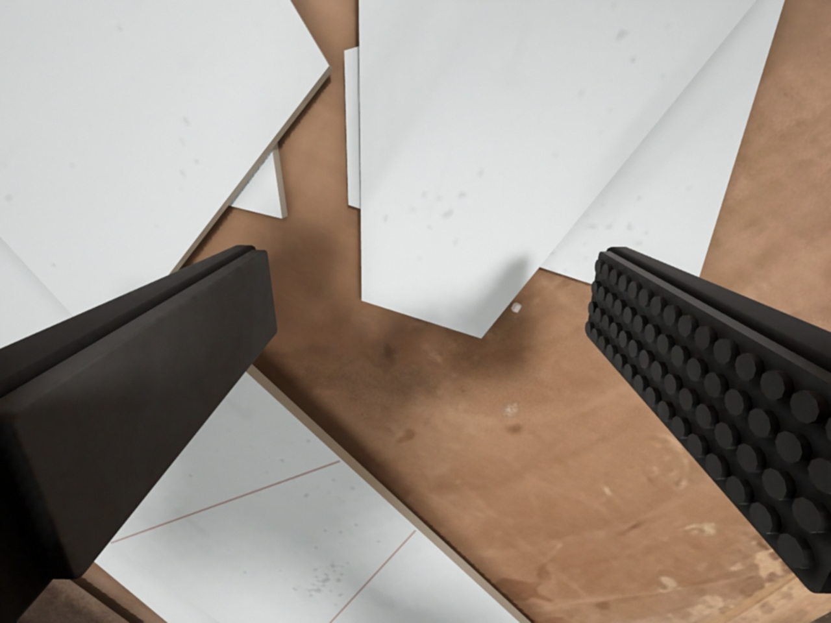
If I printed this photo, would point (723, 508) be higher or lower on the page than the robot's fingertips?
lower
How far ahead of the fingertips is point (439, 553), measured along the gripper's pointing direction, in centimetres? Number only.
3.3
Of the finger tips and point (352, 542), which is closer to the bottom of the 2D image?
point (352, 542)
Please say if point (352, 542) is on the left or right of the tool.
left
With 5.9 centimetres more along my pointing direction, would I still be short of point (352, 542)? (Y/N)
N
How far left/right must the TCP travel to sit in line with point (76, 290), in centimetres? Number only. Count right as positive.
-11.9
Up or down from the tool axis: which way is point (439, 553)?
down
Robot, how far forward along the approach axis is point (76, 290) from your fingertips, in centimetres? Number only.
3.0
